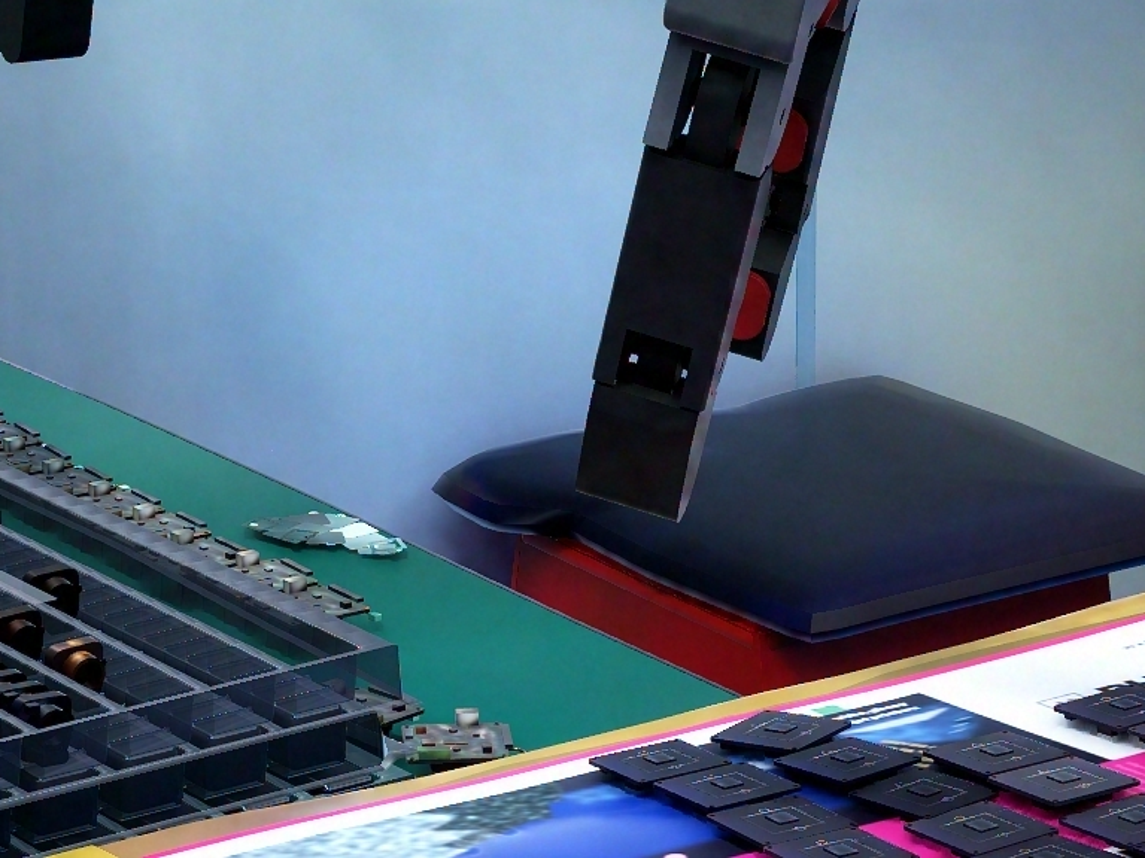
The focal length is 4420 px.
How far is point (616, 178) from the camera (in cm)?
308.3
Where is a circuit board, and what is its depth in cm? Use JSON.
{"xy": [1041, 785], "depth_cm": 150.2}
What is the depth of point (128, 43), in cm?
283.4
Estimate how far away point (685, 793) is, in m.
1.513
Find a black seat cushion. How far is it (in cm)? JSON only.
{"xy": [951, 529], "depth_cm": 283.9}
